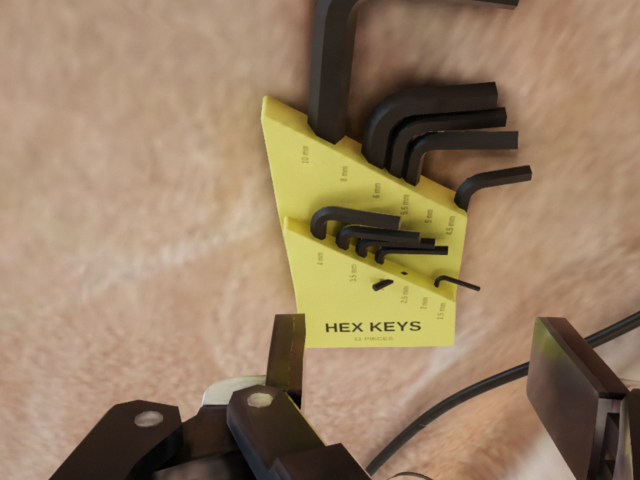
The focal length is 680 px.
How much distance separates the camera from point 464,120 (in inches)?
6.62

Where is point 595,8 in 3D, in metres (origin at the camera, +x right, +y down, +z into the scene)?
(0.063, -0.053, 0.157)

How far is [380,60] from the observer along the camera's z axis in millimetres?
166

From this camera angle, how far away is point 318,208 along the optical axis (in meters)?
0.180

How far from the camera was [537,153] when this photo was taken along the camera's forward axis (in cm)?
18.4

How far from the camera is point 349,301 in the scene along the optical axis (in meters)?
0.194

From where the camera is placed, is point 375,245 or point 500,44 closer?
point 500,44

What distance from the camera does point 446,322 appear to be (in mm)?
199

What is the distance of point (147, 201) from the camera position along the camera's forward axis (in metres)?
0.194

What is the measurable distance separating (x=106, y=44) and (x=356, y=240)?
0.265ft

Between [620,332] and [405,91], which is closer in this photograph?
[405,91]

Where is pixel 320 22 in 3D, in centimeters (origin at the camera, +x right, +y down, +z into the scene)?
(0.0, -4.9, 15.3)

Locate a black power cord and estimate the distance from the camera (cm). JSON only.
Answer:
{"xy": [454, 398], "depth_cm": 23.3}

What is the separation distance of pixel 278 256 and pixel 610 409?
107 mm

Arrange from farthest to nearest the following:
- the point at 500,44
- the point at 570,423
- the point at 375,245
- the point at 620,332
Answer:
the point at 620,332 → the point at 375,245 → the point at 500,44 → the point at 570,423

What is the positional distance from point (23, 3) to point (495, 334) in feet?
0.553

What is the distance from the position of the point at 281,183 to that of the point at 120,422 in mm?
82

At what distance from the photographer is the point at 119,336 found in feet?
0.753
